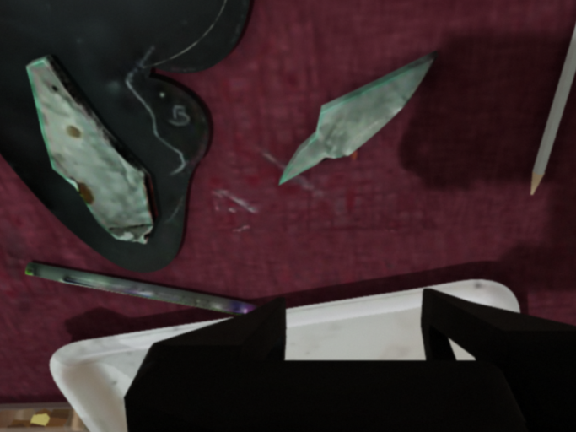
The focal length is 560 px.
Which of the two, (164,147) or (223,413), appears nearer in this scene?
(223,413)

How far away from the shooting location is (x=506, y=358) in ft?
0.351

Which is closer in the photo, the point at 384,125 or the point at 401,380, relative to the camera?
the point at 401,380

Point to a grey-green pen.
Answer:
(95, 283)

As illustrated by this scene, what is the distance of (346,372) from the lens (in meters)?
0.104

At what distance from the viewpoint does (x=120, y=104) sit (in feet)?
0.896

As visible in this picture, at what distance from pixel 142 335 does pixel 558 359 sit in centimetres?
28.3

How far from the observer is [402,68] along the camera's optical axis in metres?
0.254

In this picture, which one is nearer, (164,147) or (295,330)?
(164,147)

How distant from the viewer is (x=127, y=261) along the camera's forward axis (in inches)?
13.06

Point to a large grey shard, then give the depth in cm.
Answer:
(78, 146), 28.0 cm

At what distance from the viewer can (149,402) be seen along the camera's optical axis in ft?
0.331

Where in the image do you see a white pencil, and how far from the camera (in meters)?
(546,148), 0.269 meters

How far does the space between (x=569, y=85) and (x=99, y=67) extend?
215 mm

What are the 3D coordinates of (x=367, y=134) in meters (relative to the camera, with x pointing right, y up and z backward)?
(0.038, 0.039, -0.270)

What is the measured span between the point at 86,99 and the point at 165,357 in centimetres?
19.6

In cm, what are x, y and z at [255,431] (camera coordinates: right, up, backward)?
(-0.6, -3.7, -9.6)

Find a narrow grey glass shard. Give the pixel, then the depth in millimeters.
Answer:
[340,116], 265 millimeters

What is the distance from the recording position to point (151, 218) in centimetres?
30.4

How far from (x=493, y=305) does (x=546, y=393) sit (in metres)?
0.217

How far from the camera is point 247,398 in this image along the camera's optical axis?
10.1 cm
